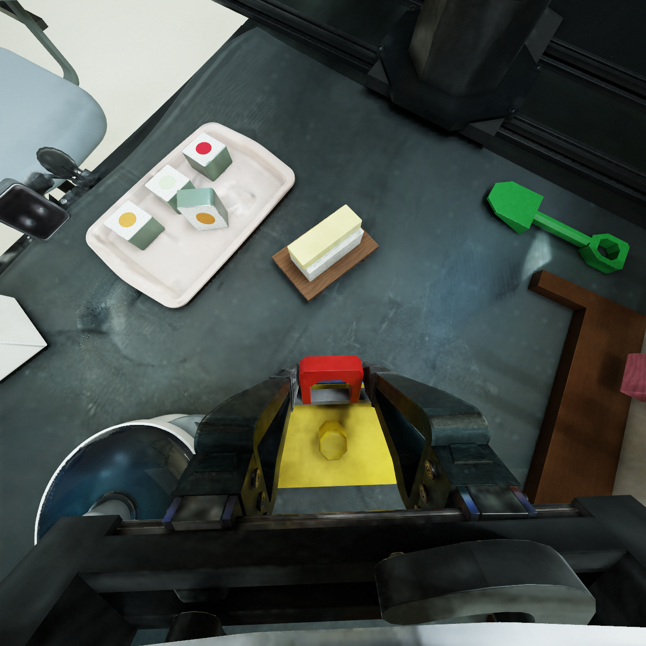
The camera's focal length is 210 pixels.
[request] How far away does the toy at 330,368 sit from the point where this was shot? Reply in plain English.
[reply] The camera's distance to the toy at 330,368 comes out to 12.5 cm.
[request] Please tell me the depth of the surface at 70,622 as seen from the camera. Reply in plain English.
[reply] The distance from the camera to the surface at 70,622 is 4.3 cm.
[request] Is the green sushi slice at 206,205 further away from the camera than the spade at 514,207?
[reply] no
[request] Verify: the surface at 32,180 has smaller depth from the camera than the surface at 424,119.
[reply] yes
